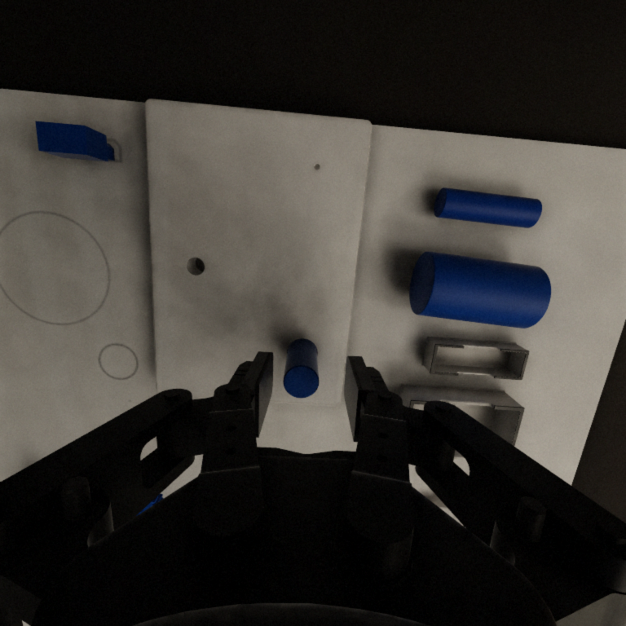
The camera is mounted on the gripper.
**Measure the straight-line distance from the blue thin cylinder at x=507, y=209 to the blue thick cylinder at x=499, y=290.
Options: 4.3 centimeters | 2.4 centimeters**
4.3 centimeters

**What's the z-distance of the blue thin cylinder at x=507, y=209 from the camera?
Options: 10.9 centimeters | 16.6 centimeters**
16.6 centimeters

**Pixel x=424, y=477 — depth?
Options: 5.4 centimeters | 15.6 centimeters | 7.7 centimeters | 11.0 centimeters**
11.0 centimeters

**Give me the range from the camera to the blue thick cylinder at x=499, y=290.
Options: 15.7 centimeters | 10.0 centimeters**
15.7 centimeters

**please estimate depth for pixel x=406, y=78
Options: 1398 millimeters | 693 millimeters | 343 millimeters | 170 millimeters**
170 millimeters

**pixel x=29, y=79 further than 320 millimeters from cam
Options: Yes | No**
No

